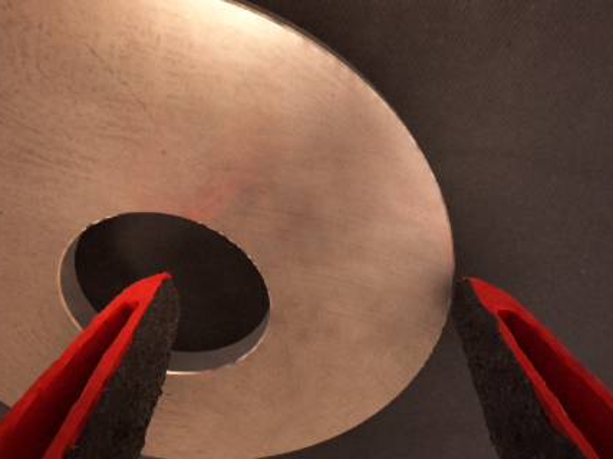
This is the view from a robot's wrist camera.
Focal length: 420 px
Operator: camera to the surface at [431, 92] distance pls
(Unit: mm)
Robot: It's about 109 mm away.
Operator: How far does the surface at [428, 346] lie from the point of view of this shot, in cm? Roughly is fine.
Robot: 11 cm, roughly.
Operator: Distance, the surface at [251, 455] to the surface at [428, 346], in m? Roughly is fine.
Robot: 0.07 m or so.
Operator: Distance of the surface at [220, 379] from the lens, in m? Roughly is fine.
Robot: It's about 0.12 m away.
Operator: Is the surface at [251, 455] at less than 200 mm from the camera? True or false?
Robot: True.
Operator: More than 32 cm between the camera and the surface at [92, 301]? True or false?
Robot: False.
